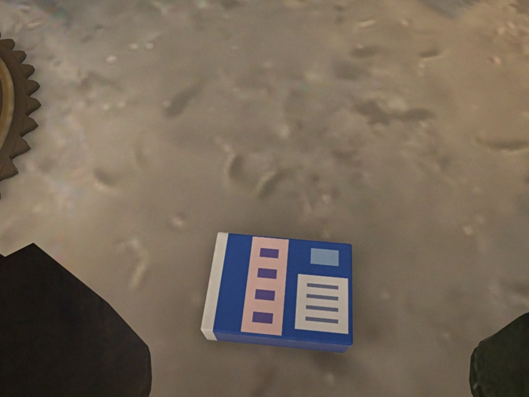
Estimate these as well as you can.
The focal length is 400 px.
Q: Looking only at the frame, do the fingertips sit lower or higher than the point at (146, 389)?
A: higher
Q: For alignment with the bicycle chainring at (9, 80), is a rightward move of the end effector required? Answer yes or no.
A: no
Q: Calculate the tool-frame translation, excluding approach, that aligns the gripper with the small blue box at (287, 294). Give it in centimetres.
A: 0.2 cm left, 1.5 cm down
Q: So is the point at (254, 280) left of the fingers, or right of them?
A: left
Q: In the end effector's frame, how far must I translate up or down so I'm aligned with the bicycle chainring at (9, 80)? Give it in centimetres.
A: 7.3 cm up
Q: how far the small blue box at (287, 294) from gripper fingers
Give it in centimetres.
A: approx. 6.0 cm
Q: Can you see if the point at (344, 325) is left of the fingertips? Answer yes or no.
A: no
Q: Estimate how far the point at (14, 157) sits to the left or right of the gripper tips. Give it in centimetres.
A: 13.9 cm left
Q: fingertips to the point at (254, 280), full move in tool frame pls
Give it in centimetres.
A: 1.5 cm left, 1.1 cm down, 6.2 cm forward
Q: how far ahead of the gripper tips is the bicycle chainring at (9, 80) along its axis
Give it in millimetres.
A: approx. 148 mm
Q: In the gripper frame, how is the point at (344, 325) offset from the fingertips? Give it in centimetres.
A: 1.9 cm right, 2.4 cm down, 5.1 cm forward
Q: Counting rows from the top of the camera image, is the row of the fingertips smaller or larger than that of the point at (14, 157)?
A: larger
